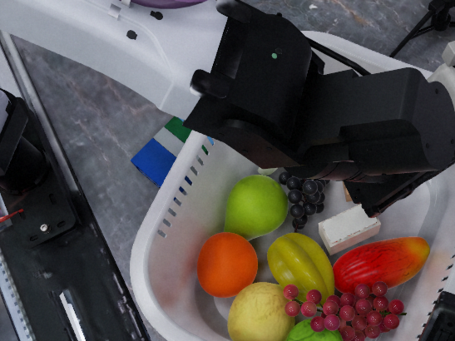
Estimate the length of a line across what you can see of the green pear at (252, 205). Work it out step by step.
Actual size: about 6.8 cm
Opposite edges: (228, 197), (285, 218)
Size in pixels = sqrt((285 - 228)^2 + (218 - 197)^2) = 61 px
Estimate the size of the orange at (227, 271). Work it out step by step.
Actual size: about 7.1 cm
Opposite edges: (227, 232), (227, 297)
Size in pixels = 297 - 232 = 65 px
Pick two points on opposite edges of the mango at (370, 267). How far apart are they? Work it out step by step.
Actual size: about 11.0 cm
Opposite edges: (334, 277), (429, 252)
Size in pixels = sqrt((429 - 334)^2 + (277 - 252)^2) = 98 px
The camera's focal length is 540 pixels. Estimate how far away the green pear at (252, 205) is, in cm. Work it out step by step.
Depth = focal length * actual size / size in pixels = 540 * 6.8 / 61 = 60.2 cm
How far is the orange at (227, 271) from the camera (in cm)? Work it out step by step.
Depth = focal length * actual size / size in pixels = 540 * 7.1 / 65 = 59.0 cm
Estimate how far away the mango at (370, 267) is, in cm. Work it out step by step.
Depth = focal length * actual size / size in pixels = 540 * 11.0 / 98 = 60.6 cm
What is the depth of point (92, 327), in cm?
63.5
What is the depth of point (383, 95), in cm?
32.8
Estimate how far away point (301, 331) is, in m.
0.565
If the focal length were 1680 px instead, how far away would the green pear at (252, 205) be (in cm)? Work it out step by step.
Depth = focal length * actual size / size in pixels = 1680 * 6.8 / 61 = 187.3 cm
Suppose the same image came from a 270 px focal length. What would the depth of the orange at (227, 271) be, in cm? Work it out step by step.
Depth = focal length * actual size / size in pixels = 270 * 7.1 / 65 = 29.5 cm
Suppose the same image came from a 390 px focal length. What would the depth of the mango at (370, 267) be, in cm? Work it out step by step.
Depth = focal length * actual size / size in pixels = 390 * 11.0 / 98 = 43.8 cm
